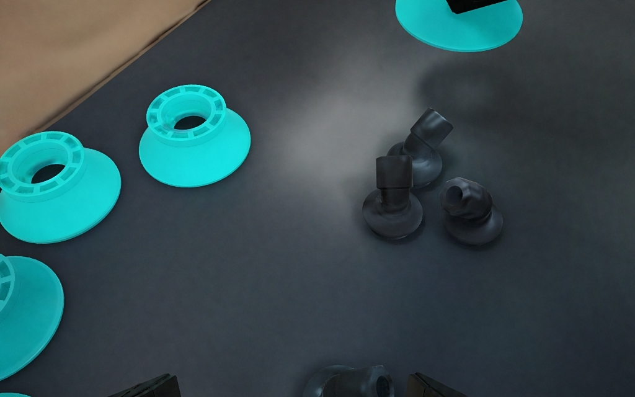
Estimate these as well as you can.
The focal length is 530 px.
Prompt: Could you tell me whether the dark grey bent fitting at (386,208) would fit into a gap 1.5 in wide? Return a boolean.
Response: true

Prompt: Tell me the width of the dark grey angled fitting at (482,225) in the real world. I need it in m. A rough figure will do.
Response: 0.03 m

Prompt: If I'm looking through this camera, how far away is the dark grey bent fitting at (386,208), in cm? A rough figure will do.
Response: 25 cm

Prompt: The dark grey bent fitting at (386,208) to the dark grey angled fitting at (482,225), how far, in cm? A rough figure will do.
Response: 5 cm

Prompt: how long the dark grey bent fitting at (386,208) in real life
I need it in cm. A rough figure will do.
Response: 4 cm

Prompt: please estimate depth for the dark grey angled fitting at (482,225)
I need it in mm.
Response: 251 mm

